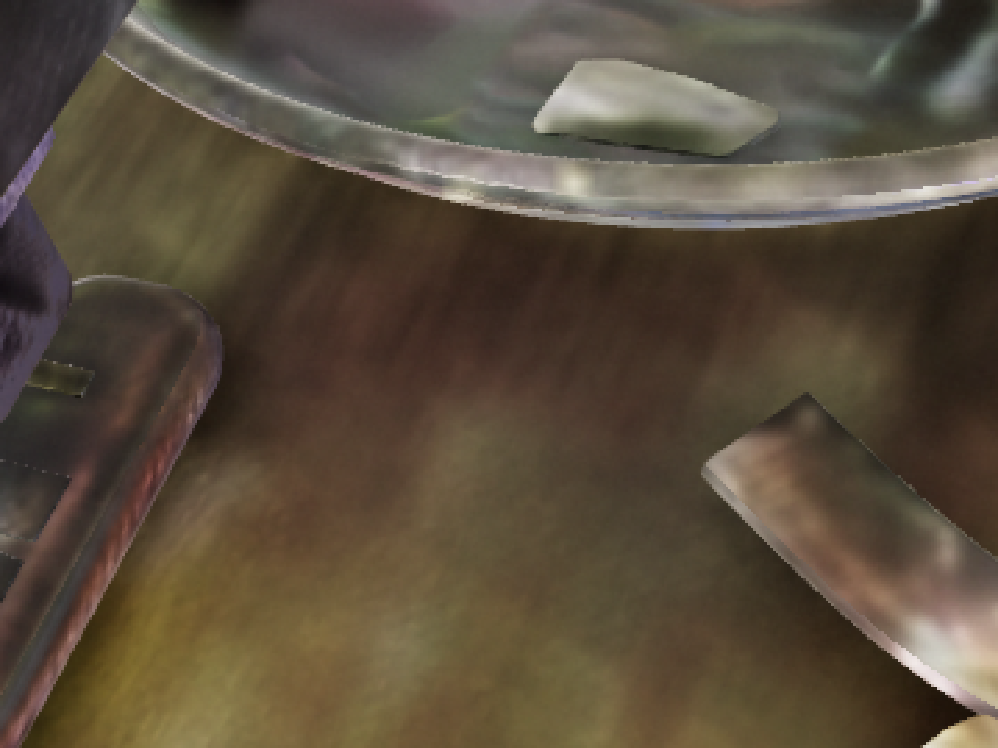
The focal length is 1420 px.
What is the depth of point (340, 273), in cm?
24.5
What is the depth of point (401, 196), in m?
0.250
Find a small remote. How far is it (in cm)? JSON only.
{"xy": [115, 382], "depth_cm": 22.7}
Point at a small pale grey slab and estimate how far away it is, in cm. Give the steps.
Location: (690, 118)
Edge pixels: (553, 94), (780, 126)
Size in pixels = sqrt((780 - 553)^2 + (126 - 94)^2) = 229 px
Physical size: about 3.7 cm
Depth = focal length * physical size / size in pixels = 1420 * 3.7 / 229 = 22.9 cm
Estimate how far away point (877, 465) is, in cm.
17.7
